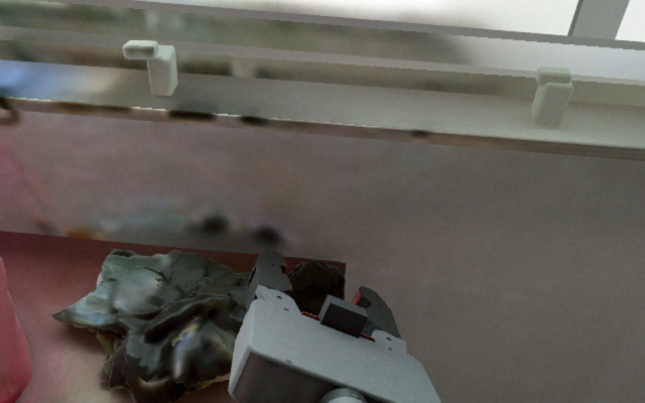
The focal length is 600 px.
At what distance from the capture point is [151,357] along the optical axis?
2.188ft

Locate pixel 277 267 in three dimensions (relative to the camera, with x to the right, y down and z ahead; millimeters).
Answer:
(-51, 75, 688)

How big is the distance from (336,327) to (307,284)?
0.605 feet

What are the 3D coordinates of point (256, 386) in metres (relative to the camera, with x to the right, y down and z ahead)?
(-0.051, 0.142, 0.463)

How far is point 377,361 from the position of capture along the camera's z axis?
541 millimetres

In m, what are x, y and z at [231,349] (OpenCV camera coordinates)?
(-0.102, 0.164, 0.672)

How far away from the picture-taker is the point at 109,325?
0.704m

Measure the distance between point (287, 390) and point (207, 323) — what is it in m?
0.252

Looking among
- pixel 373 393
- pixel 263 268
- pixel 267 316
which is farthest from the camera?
pixel 263 268

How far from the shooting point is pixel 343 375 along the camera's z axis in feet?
1.582

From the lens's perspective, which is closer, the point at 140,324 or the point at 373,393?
the point at 373,393

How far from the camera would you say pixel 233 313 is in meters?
0.699

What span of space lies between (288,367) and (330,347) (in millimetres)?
72

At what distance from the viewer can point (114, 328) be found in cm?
70.3

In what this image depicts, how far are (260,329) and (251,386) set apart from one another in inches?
2.00

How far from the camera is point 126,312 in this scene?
71.0cm

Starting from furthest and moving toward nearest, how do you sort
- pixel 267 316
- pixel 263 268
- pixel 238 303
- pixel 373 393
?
1. pixel 238 303
2. pixel 263 268
3. pixel 267 316
4. pixel 373 393

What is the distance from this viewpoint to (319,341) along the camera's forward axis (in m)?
0.529

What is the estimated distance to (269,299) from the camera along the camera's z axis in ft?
1.902

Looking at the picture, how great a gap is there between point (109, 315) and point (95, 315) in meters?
0.016

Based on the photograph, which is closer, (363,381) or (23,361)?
(363,381)

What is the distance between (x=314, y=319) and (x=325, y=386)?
111 millimetres

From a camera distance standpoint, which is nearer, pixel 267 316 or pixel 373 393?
pixel 373 393
